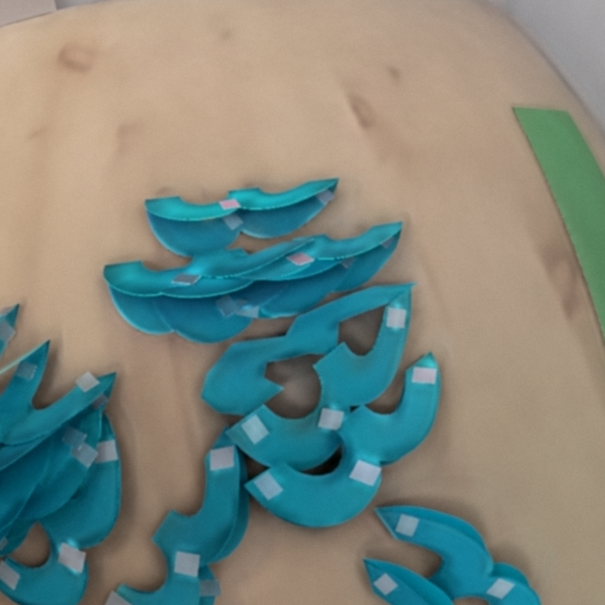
The depth of the green paper strip located at 559,156 is 252 millimetres.
Point 130,443 has a depth from the camera of 159 millimetres.
Along the camera's viewing axis, point 378,394 is 175 millimetres out.
Compared with point 184,79, point 420,30 is farther from the lens by 55 millimetres.
A straight line from point 406,583 to the green paper strip located at 559,156 would be 271 millimetres long.
